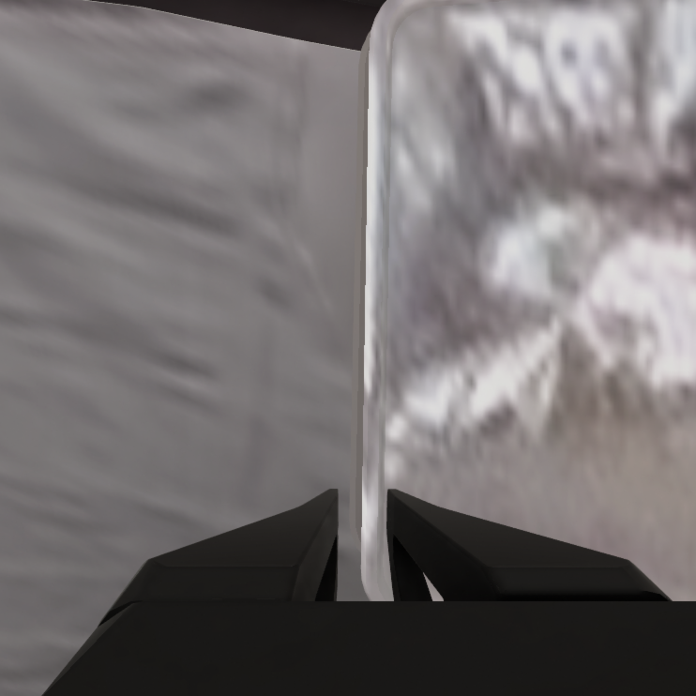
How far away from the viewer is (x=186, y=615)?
37 mm

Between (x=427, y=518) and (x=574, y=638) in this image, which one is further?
(x=427, y=518)

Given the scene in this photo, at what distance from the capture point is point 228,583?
4.0cm

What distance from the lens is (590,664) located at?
34 millimetres

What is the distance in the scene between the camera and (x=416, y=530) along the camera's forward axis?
7.5 cm

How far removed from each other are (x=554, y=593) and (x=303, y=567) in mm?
28

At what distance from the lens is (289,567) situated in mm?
43

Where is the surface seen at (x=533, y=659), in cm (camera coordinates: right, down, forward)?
(1.6, 2.8, 3.4)

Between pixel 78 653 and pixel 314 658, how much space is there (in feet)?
0.070

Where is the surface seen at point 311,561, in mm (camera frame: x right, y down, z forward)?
(-5, 31, 54)

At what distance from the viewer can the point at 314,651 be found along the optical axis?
3.4 centimetres

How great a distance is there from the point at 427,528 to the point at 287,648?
38 mm

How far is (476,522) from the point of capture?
2.65 inches

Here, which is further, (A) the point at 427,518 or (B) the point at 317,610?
(A) the point at 427,518

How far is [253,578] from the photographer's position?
4.1 centimetres

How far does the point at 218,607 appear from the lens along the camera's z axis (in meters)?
0.038

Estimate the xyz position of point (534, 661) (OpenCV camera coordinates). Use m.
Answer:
(0.016, 0.028, 0.034)

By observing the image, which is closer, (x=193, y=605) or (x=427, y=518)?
(x=193, y=605)
